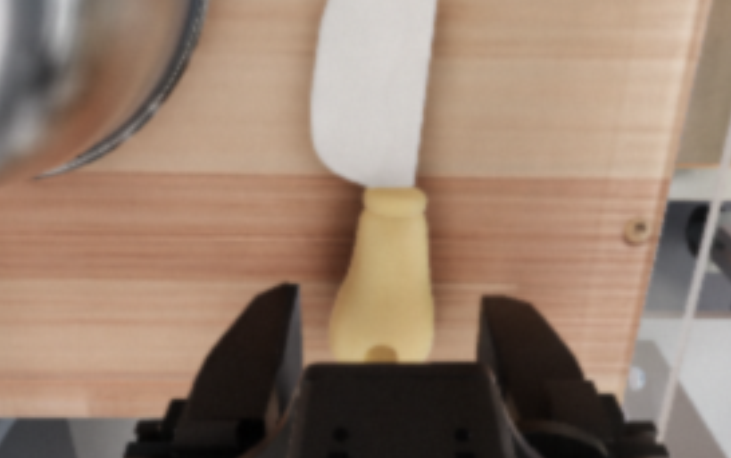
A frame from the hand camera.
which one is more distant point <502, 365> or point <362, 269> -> Point <362, 269>.
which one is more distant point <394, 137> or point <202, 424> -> Point <394, 137>.
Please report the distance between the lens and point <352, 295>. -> 17.4 centimetres.
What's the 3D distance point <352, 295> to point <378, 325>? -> 1.0 centimetres.
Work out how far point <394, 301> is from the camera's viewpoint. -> 17.2 centimetres.
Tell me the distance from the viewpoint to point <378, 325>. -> 17.3 centimetres.
